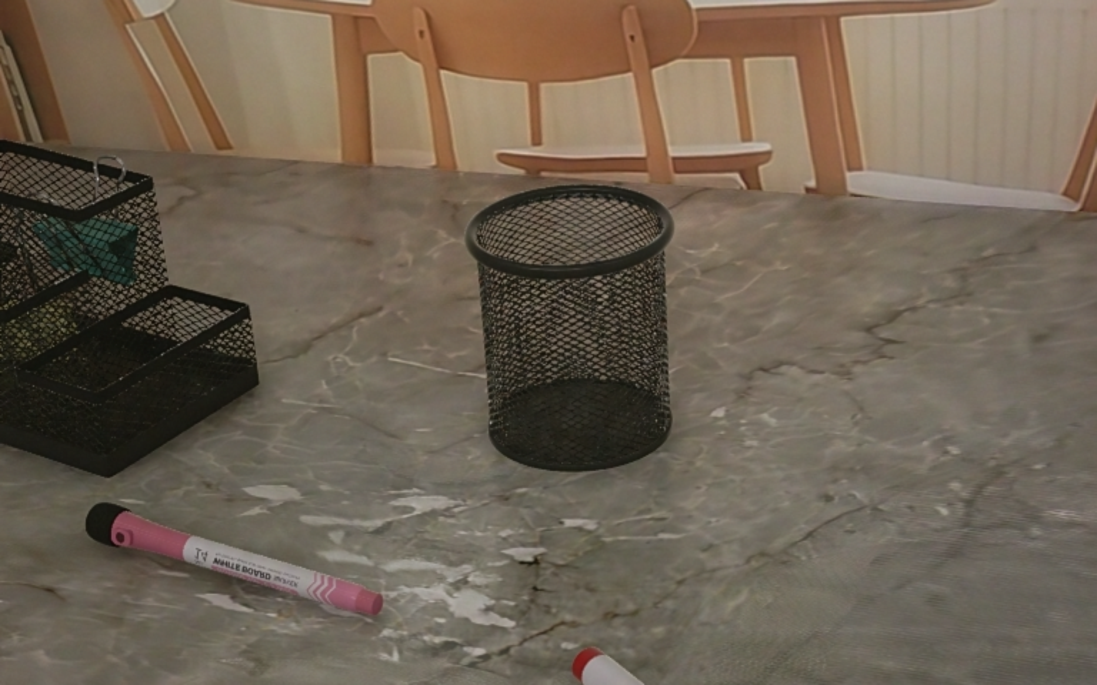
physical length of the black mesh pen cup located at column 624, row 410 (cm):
12.8
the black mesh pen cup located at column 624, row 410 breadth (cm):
8.4
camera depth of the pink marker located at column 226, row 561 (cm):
89.1
